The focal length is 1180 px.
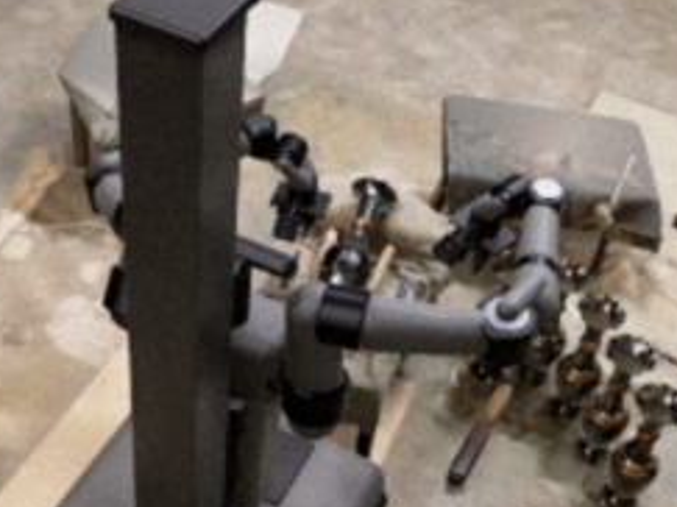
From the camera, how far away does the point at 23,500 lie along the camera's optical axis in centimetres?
217.9

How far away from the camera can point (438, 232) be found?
2.334m

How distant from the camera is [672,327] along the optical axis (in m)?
2.671

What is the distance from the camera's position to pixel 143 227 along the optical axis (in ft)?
4.515

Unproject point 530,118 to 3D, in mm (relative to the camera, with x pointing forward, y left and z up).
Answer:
(2751, -451, 315)

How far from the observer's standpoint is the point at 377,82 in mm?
3262

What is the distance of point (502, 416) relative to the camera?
2433mm

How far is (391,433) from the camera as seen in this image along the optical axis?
7.787 feet

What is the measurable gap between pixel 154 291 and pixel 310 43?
2033 millimetres

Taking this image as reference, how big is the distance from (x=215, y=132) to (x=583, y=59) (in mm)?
2374

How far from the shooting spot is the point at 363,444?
2.230 meters

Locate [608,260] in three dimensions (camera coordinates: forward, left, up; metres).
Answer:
(2.815, -0.654, -0.017)

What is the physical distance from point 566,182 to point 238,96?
1430mm

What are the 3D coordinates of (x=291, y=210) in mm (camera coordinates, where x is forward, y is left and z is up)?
(2127, 83, 77)

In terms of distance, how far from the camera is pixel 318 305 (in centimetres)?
159.8

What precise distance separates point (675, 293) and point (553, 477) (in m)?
0.666
